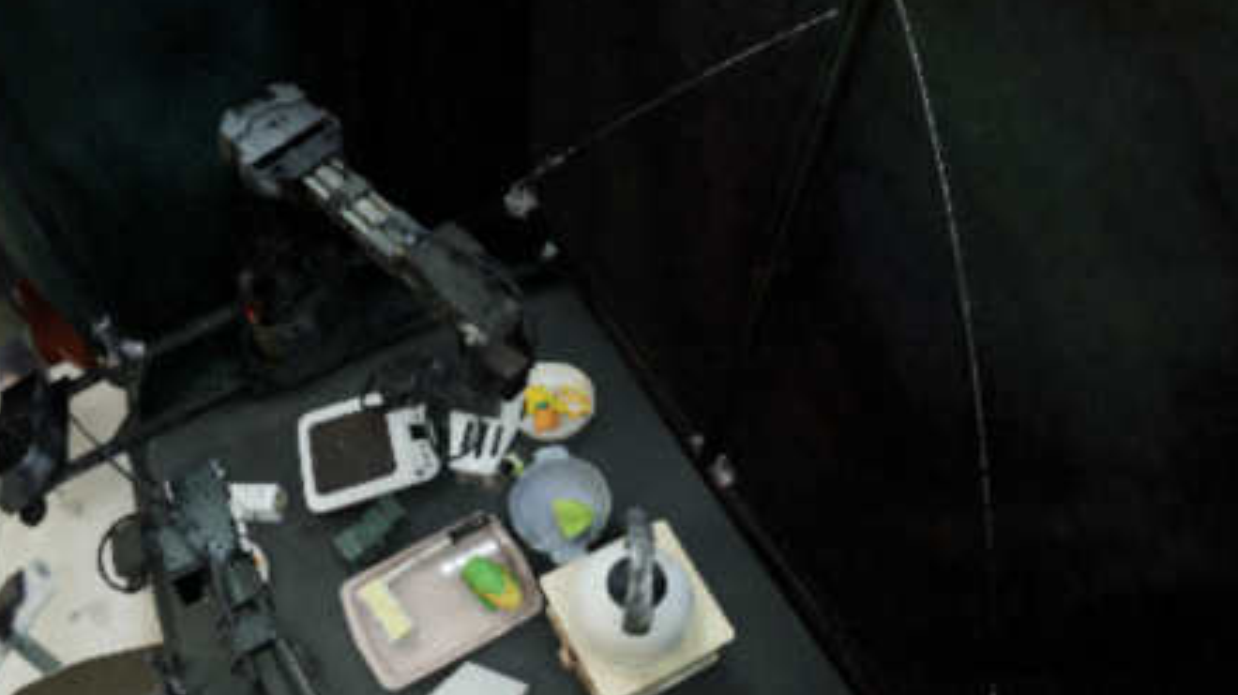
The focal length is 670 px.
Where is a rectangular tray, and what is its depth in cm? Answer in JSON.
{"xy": [431, 586], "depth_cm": 73.2}
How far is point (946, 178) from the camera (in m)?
0.393
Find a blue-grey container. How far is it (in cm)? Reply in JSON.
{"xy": [530, 502], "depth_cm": 80.5}
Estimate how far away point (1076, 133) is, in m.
0.301
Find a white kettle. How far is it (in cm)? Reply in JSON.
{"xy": [611, 637], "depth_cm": 58.6}
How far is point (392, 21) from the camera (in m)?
0.699
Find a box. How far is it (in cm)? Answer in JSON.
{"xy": [603, 682], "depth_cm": 61.0}
